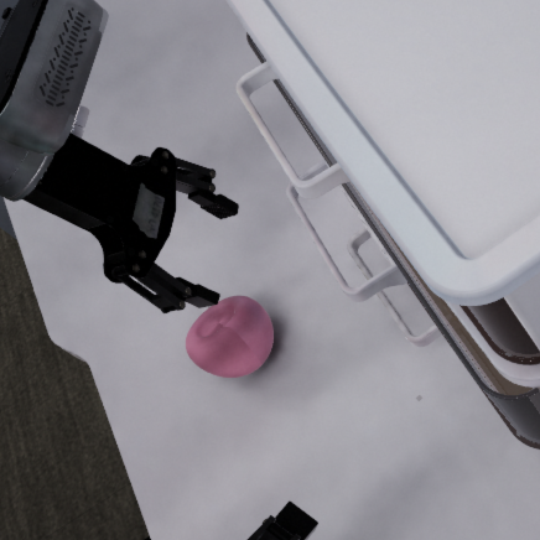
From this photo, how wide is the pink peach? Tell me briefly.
About 6.3 centimeters.
